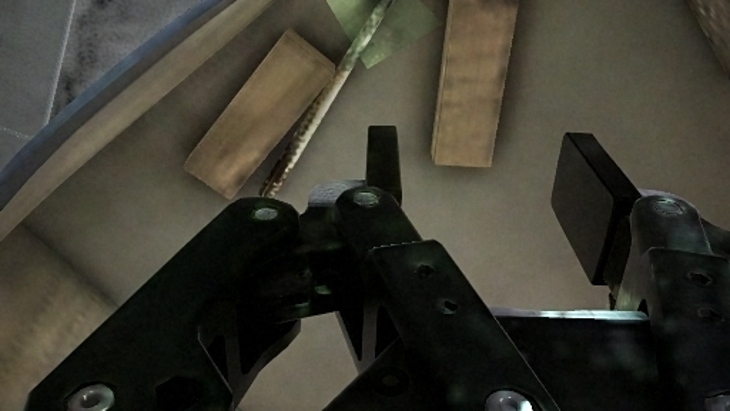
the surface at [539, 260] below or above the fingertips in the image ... below
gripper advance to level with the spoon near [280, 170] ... 11.5 cm
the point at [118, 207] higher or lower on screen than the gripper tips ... lower
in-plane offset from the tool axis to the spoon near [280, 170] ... 6.6 cm to the left, 5.8 cm down
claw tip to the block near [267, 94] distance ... 12.6 cm
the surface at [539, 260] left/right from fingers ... 6.0 cm to the right
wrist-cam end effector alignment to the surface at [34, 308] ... 17.6 cm to the left, 11.0 cm down
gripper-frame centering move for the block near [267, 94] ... 6.8 cm to the left, 1.9 cm down
